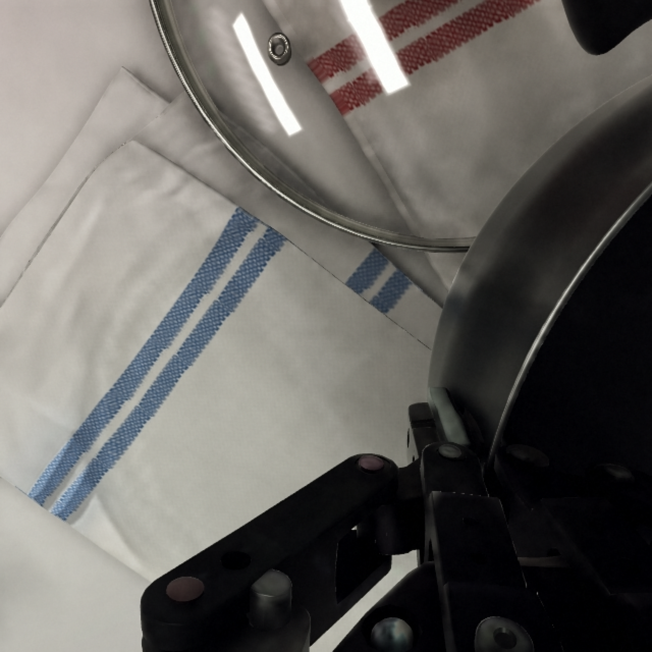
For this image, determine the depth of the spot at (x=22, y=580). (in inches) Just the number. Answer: 12
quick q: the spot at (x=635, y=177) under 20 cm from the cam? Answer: yes
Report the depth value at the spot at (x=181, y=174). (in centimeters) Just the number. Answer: 23
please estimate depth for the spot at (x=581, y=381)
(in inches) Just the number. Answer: 9
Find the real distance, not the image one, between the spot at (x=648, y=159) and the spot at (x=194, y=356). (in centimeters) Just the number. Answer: 20
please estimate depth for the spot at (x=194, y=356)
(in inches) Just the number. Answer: 10
